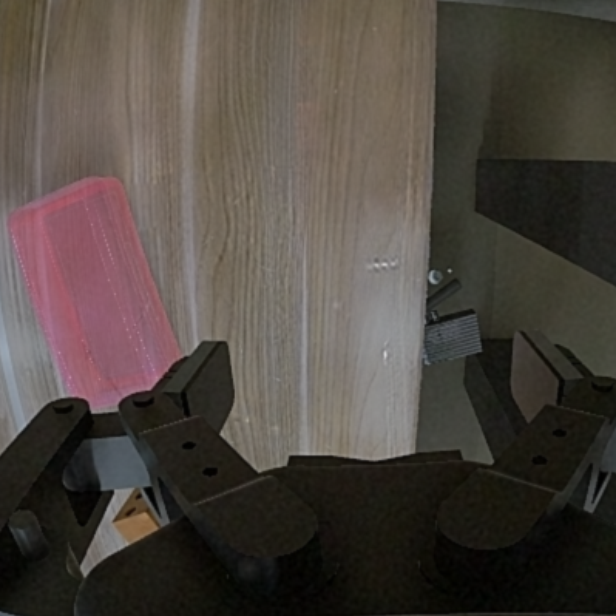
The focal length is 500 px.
**Question:** Estimate depth: the translucent pink container near (76, 306). (in centimeters) Round it. Leave out the unit.
**Answer:** 42

**Question:** Distance of the surface at (588, 5) from the lens in centimeters? Round it. Leave out the unit.
**Answer:** 94

**Question:** What's the depth of the surface at (465, 374) in this frame in centimeters? Round it. Leave out the unit.
**Answer:** 135

**Question:** The surface at (159, 25) vs the surface at (159, 433), which is nearer the lens?
**Answer:** surface at (159, 433)

